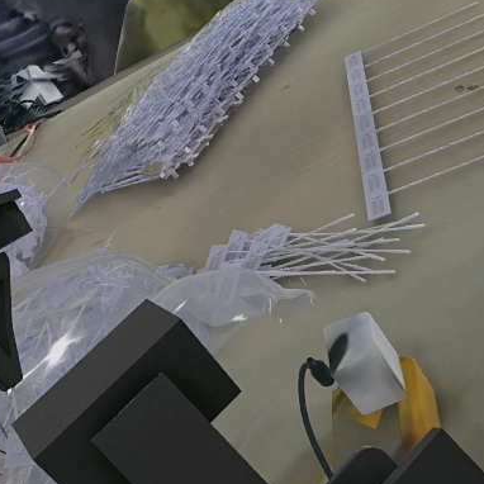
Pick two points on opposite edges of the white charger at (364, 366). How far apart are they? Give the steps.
Real span ≈ 5.7 cm
Edges: (345, 318), (381, 407)
Span in pixels = √((381 − 345)² + (407 − 318)²) = 96 px
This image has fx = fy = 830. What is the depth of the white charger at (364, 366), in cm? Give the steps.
Depth = focal length × real span / span in pixels = 830 × 5.7 / 96 = 49.3 cm
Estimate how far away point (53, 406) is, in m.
0.18
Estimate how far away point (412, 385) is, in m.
0.51
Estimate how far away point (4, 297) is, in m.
0.50
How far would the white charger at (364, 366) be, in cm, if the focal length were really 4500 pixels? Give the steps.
Depth = focal length × real span / span in pixels = 4500 × 5.7 / 96 = 267.2 cm
